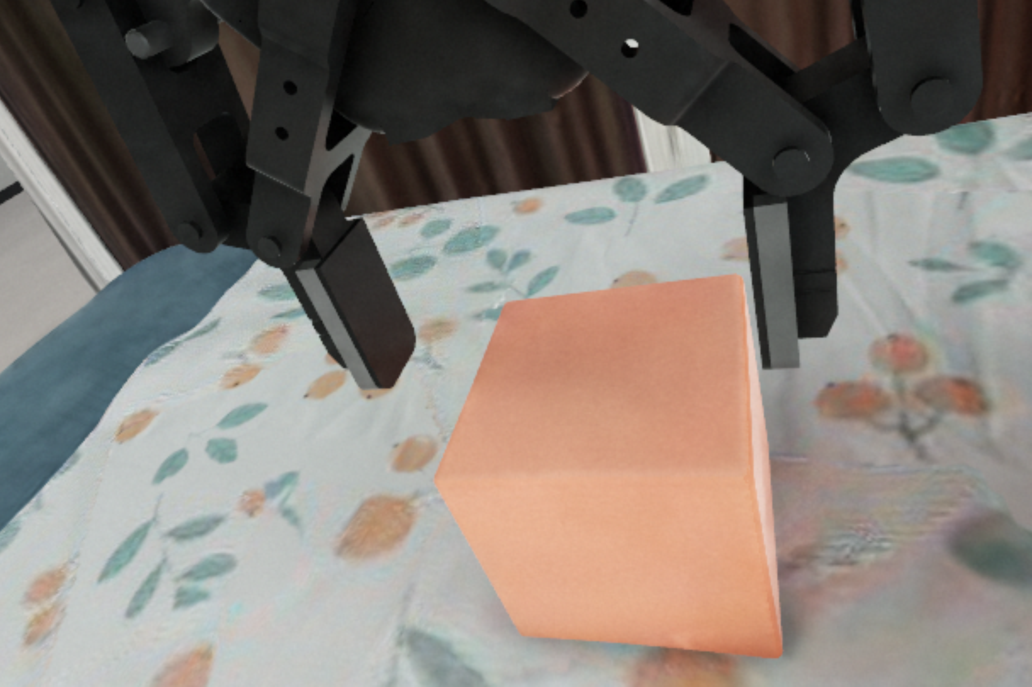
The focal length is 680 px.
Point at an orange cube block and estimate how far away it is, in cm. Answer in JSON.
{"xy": [649, 525], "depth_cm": 14.8}
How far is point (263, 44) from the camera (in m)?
0.109
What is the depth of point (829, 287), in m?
0.120
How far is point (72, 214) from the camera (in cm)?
60.7
